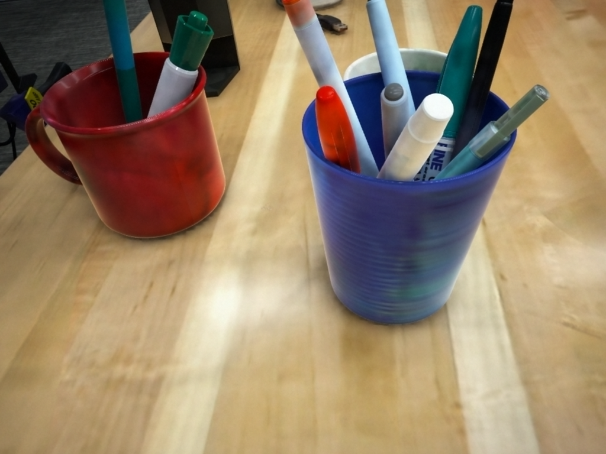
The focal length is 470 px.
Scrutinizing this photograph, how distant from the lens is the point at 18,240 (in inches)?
11.39

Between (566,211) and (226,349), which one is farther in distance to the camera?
(566,211)

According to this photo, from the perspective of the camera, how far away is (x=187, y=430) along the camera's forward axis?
0.641ft

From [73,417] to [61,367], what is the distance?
2.9 cm

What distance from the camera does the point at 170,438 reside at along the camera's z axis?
0.194 m

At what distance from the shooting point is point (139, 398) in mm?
208

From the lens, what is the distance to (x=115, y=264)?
0.268m

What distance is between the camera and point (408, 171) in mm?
147

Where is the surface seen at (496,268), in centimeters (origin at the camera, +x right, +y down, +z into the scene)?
(10.2, 2.2, 24.5)

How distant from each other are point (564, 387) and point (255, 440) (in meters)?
0.131

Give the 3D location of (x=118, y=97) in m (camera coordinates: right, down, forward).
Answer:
(-0.116, -0.081, 0.294)

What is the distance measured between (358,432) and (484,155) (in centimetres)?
11.9

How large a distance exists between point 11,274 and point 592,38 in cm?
50.5

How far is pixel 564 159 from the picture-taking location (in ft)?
1.002

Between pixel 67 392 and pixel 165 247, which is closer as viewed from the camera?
pixel 67 392

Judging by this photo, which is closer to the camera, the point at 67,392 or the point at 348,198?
the point at 348,198

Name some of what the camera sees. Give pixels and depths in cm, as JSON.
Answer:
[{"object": "translucent writing utensil", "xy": [457, 166], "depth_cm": 17.3}, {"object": "black pen", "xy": [486, 57], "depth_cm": 18.0}, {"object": "marker", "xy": [432, 116], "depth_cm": 12.3}, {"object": "blue cup", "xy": [379, 264], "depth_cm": 18.8}]

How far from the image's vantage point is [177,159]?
250 millimetres
